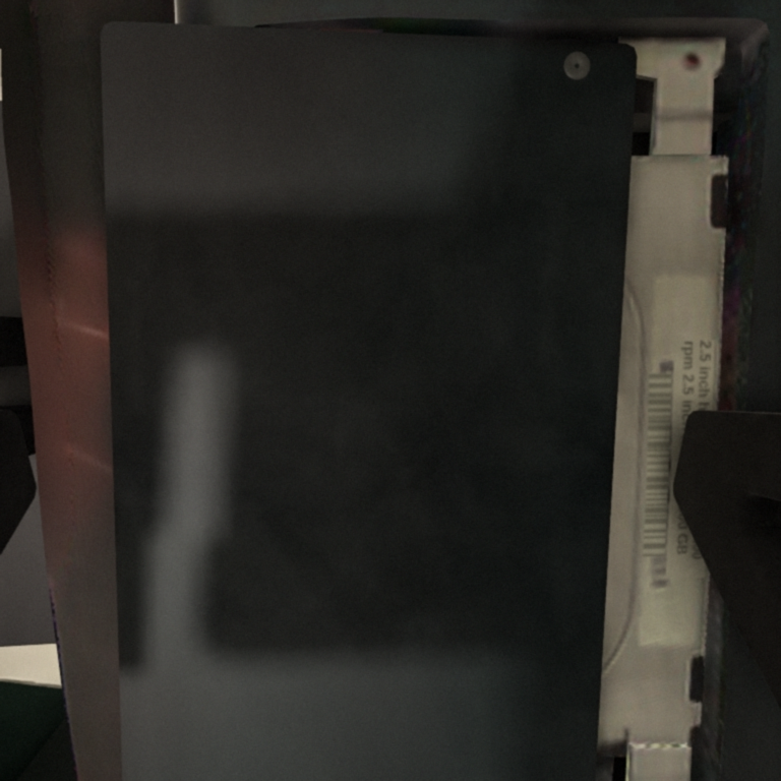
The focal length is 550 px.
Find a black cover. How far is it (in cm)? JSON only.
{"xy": [322, 603], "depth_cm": 8.8}
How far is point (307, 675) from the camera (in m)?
0.09
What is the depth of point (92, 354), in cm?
10.9
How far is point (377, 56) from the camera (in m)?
0.08
